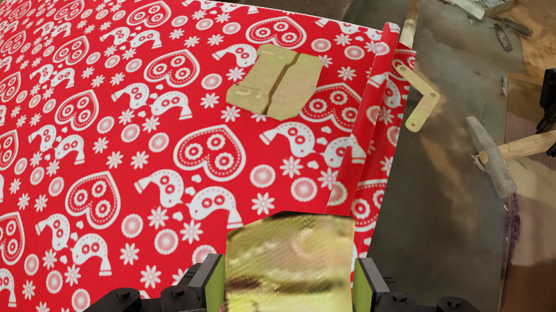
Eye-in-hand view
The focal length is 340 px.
<question>How far is the hammer located at column 518, row 149 from where the fingertips are? Answer in centimeters.</question>
<answer>38.9 cm</answer>
